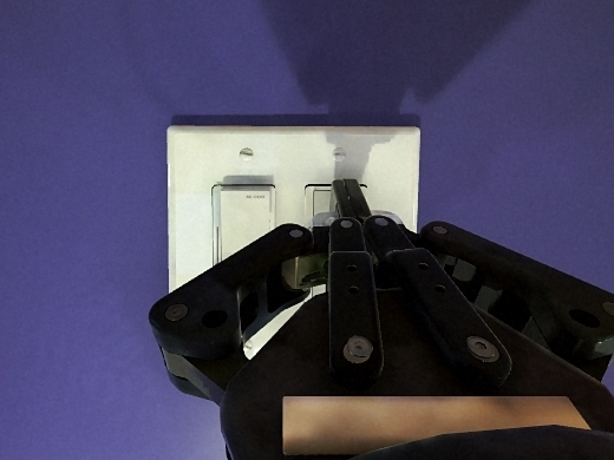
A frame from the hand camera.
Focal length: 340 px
Operator: depth from camera for pixel (548, 222)
Robot: 19.0 centimeters
Operator: Calculate the distance from pixel (148, 54) to pixel (242, 10).
Robot: 5.2 centimeters
Operator: the depth at pixel (468, 375)?
Robot: 7.2 centimeters
Operator: Distance between pixel (548, 222) and pixel (468, 375) please
Robot: 15.4 centimeters
